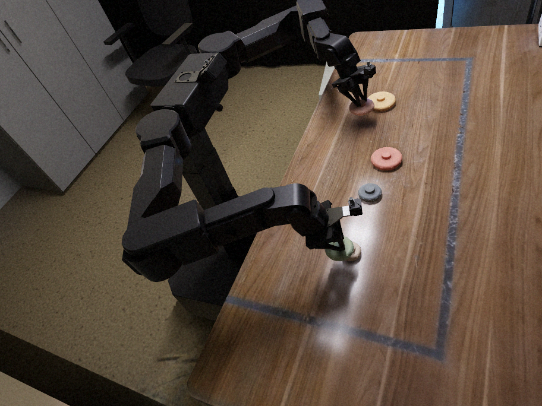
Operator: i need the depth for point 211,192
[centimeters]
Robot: ~144 centimeters
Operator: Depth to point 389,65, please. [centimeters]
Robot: ~142 centimeters
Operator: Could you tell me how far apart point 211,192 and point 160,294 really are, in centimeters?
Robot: ~90 centimeters
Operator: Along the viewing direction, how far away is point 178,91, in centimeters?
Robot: ~108 centimeters
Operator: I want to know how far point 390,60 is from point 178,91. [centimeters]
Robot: ~82 centimeters
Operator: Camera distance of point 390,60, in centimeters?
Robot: ~144 centimeters
